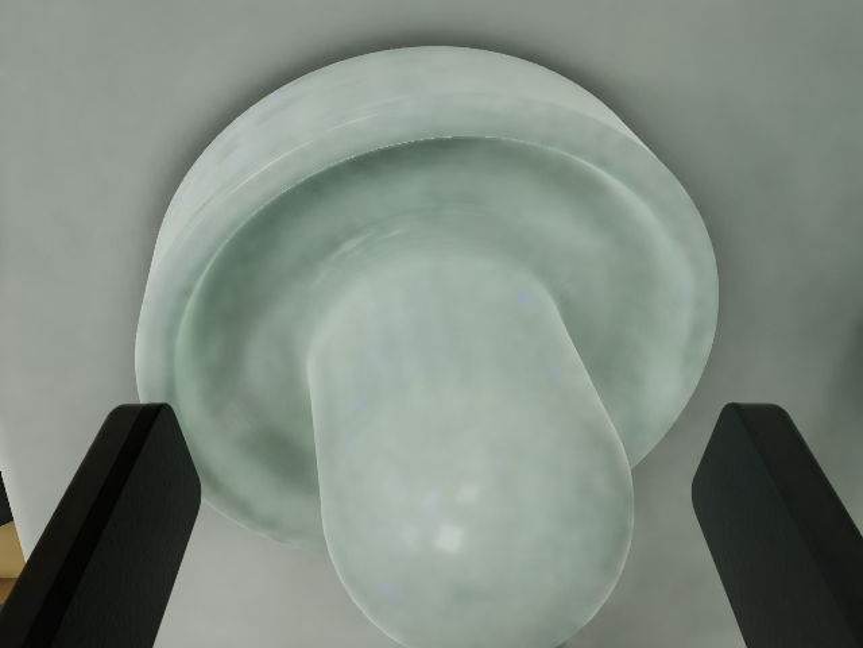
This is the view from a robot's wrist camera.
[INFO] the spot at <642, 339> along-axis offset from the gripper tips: 25 mm.
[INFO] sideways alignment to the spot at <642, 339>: Right 39 mm.
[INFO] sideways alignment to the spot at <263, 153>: Left 23 mm.
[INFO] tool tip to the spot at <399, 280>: 20 mm.
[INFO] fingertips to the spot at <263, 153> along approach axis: 7 mm.
